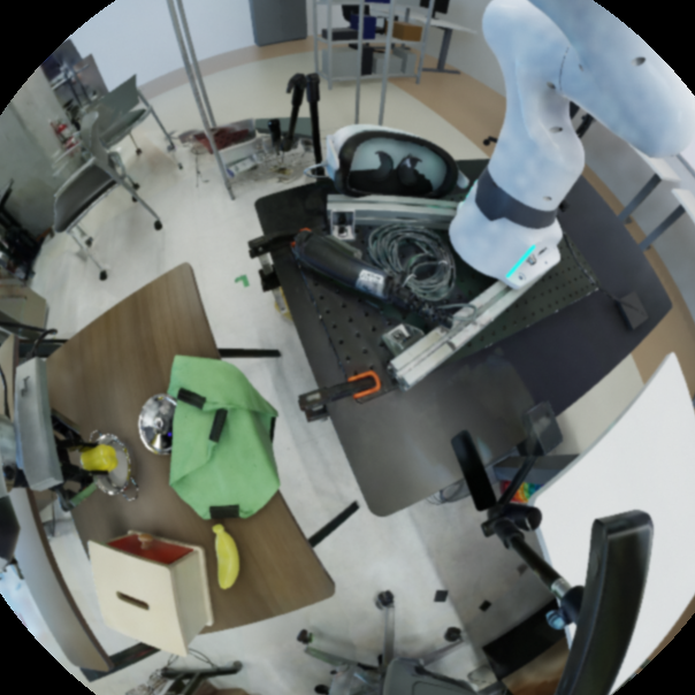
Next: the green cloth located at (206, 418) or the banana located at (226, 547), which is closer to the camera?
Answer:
the banana
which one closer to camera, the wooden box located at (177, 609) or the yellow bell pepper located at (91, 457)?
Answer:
The closer one is the wooden box.
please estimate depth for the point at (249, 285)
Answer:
128.4 centimetres or so.
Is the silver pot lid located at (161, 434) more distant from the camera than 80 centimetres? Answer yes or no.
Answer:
no
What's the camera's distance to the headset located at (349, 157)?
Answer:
It's 36.7 centimetres away.
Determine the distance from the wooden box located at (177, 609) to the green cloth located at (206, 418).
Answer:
Around 28.0 centimetres, point to point.
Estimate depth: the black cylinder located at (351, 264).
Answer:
The depth is 39.9 centimetres.
